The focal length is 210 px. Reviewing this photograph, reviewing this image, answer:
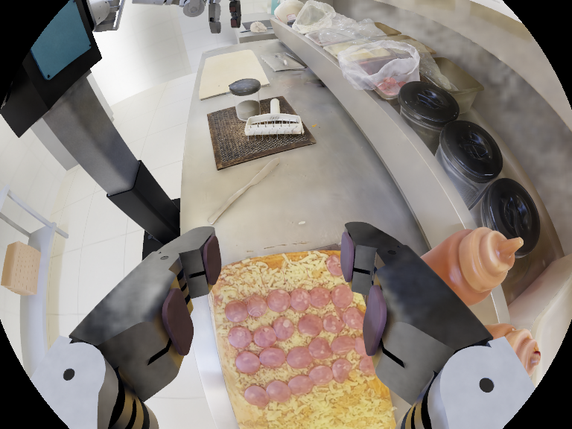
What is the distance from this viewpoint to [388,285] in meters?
0.07

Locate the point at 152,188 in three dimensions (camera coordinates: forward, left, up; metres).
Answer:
(0.688, 0.512, 0.098)

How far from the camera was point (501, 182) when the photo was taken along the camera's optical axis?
0.582 ft

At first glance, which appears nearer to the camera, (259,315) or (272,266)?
(259,315)

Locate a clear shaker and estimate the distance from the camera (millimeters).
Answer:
(250,106), 481 millimeters

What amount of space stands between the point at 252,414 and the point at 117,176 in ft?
2.28

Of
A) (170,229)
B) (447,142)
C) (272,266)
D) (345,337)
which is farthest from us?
(170,229)

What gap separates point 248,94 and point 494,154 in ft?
1.68

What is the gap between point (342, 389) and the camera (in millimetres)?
232

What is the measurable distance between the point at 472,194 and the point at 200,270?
36.2 centimetres

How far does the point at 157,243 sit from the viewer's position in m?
1.02

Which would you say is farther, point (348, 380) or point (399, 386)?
point (348, 380)

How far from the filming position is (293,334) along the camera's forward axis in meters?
0.28

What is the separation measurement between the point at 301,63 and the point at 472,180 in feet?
2.70

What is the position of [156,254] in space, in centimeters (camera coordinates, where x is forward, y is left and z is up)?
(10.3, 7.4, -2.3)

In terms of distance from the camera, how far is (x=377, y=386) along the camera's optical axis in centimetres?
23.0

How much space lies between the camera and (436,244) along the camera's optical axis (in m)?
0.30

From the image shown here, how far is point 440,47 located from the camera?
14.82 inches
